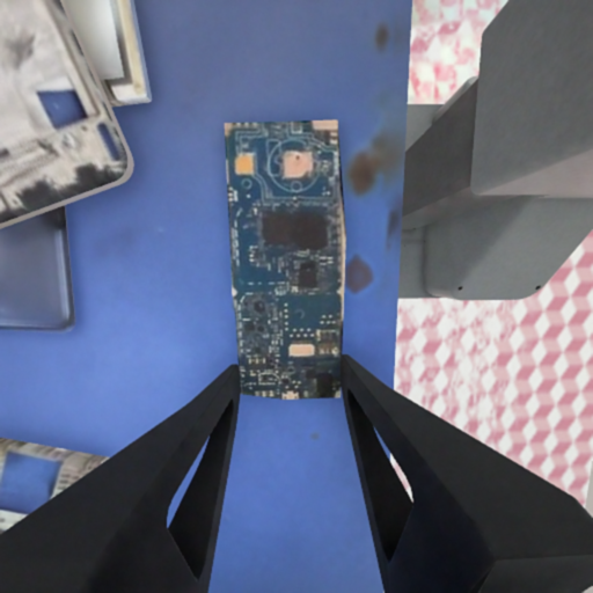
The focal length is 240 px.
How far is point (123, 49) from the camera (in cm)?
9.1
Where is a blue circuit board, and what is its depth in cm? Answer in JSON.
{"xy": [286, 330], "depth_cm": 10.8}
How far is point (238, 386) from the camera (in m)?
0.11
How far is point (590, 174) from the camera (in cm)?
20.5
